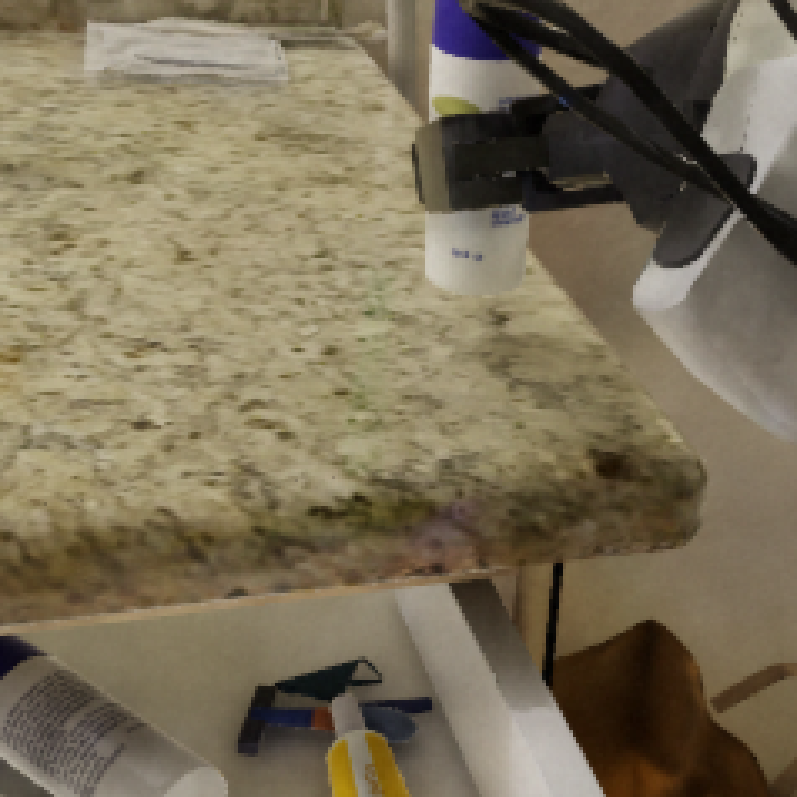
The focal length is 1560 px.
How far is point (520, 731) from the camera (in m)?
0.494
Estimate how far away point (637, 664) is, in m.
1.206
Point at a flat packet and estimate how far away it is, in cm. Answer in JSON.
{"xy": [229, 55], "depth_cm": 87.3}
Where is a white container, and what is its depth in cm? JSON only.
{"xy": [159, 778], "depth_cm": 48.9}
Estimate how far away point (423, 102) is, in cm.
102.0
